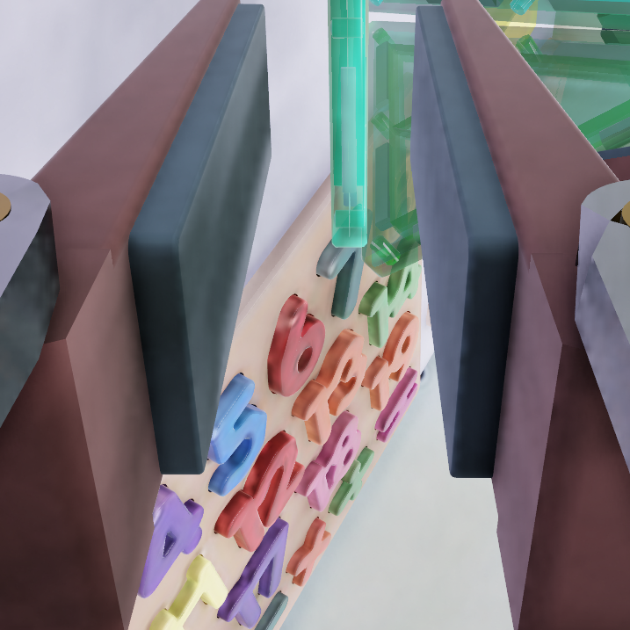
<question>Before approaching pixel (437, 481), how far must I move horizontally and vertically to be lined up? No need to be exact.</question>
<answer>right by 5 cm; down by 31 cm</answer>
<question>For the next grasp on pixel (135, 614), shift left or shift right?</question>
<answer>left</answer>
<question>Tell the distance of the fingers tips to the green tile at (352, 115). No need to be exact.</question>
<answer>4 cm</answer>
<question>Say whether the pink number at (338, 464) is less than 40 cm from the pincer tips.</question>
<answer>yes</answer>
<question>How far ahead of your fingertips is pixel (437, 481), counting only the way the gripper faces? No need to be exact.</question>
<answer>26 cm</answer>
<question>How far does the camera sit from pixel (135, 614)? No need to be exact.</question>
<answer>27 cm</answer>
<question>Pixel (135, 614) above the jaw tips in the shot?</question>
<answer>no</answer>
